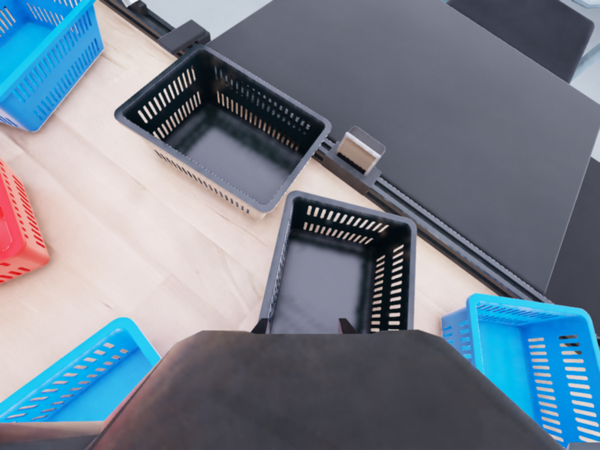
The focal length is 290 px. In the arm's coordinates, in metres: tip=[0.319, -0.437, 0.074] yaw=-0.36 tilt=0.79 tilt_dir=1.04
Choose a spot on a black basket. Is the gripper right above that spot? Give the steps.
Black basket: at (320, 270)
Spot straight below the gripper: (279, 330)
Error right in the image ≈ 0.040 m
Error up in the image ≈ 0.055 m
Image right, in the arm's axes = (cos(yaw), sin(yaw)) = (cos(-0.36), sin(-0.36)) = (0.936, -0.352)
Image up, in the arm's axes = (-sin(yaw), cos(yaw)) = (0.352, 0.936)
Move = error right × image right + error up × image up = 0.040 × (0.936, -0.352) + 0.055 × (0.352, 0.936) = (0.057, 0.037) m
Goal = tip + move = (0.319, -0.437) + (0.057, 0.037) = (0.376, -0.400) m
Distance to move = √(0.057² + 0.037²) = 0.068 m
Lined up (within 0.02 m)? 0.068 ≥ 0.02, so no
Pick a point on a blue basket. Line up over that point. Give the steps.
Blue basket: at (106, 391)
Spot straight below the gripper: (279, 330)
Error right in the image ≈ -0.131 m
Error up in the image ≈ -0.044 m
Image right, in the arm's axes = (cos(yaw), sin(yaw)) = (cos(-0.36), sin(-0.36)) = (0.936, -0.352)
Image up, in the arm's axes = (-sin(yaw), cos(yaw)) = (0.352, 0.936)
Move = error right × image right + error up × image up = -0.131 × (0.936, -0.352) + (-0.044) × (0.352, 0.936) = (-0.138, 0.005) m
Goal = tip + move = (0.319, -0.437) + (-0.138, 0.005) = (0.181, -0.432) m
Distance to move = √((-0.138)² + 0.005²) = 0.138 m
Lined up to begin with (within 0.02 m)? 0.138 ≥ 0.02, so no
